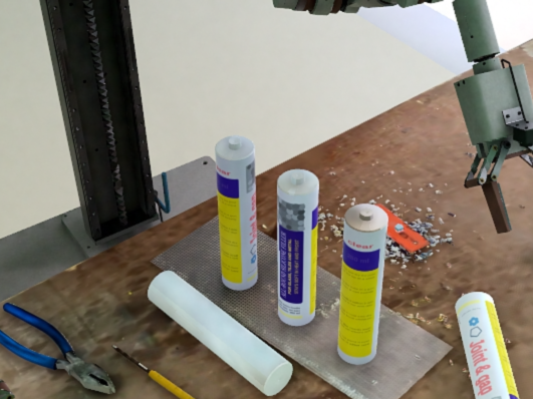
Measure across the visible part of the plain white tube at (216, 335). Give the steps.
Physical span: about 4.6 cm
Opposite edges: (207, 347), (231, 317)
Span in pixels = sqrt((231 - 207)^2 + (347 - 317)^2) = 38 px
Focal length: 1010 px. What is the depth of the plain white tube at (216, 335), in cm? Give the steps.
Depth = focal length * physical span / span in pixels = 1010 * 4.6 / 38 = 122.3 cm
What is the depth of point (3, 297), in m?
1.928
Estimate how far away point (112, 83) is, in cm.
180.6
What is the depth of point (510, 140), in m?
1.233
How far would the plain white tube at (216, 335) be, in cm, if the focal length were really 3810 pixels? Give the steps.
Depth = focal length * physical span / span in pixels = 3810 * 4.6 / 38 = 461.2 cm
